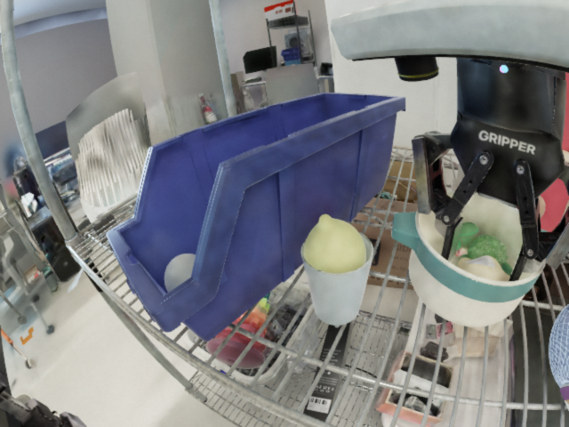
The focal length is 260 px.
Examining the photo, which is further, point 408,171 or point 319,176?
point 408,171

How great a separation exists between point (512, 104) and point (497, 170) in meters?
0.052

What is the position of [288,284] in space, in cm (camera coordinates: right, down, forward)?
(1.3, 23.2, 82.8)

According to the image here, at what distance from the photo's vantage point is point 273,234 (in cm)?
19.3

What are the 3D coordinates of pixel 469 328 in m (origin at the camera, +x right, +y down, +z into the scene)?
(0.421, 0.261, 0.442)

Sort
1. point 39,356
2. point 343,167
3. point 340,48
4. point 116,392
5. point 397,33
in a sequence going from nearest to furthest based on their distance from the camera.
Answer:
1. point 397,33
2. point 340,48
3. point 343,167
4. point 116,392
5. point 39,356

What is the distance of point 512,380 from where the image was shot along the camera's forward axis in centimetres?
33.0

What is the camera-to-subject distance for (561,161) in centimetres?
8.5

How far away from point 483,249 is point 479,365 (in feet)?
1.662

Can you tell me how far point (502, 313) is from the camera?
0.447ft

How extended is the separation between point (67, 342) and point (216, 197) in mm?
1493

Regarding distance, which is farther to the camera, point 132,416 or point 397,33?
point 132,416

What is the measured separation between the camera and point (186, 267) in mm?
202

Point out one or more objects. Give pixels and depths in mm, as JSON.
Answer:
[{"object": "blue bin", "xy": [210, 190], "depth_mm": 271}]

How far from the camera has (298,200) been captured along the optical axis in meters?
0.201

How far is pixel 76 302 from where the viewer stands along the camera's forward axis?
1146mm

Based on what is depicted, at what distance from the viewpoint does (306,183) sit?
7.89 inches

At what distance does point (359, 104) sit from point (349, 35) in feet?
0.909
